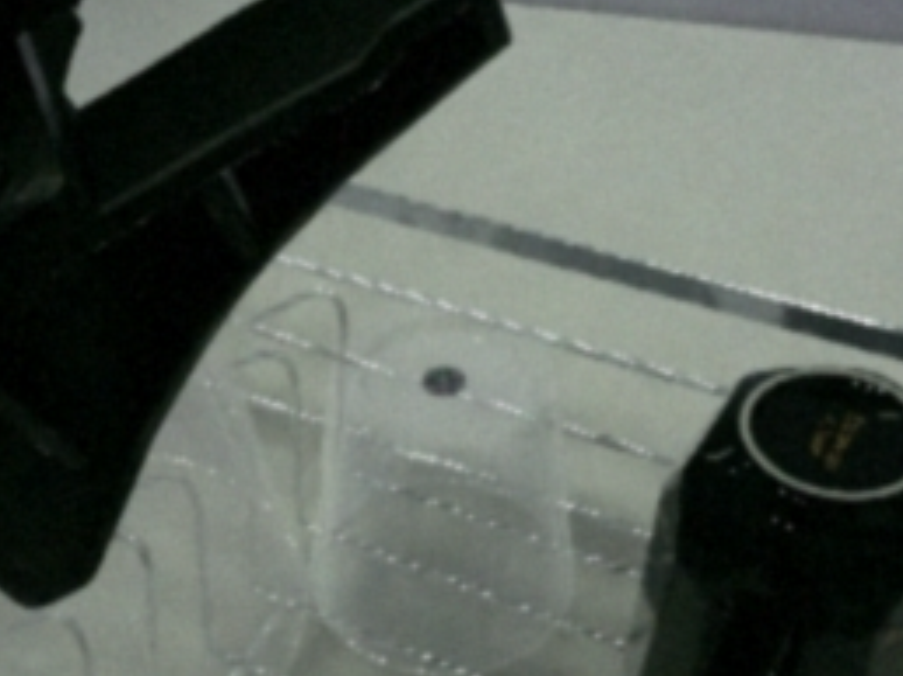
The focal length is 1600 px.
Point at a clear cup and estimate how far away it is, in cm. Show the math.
Location: (414, 432)
Opposite edges: (441, 302), (441, 675)
Size in the image = 675 - 302 = 373 px
Actual size ~ 11.3 cm
Distance from the camera = focal length * actual size / size in the image = 1600 * 11.3 / 373 = 48.5 cm
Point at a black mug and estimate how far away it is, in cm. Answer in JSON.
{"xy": [782, 583], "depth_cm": 39.1}
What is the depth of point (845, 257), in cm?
65.2
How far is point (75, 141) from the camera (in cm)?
18.3
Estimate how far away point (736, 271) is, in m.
0.65
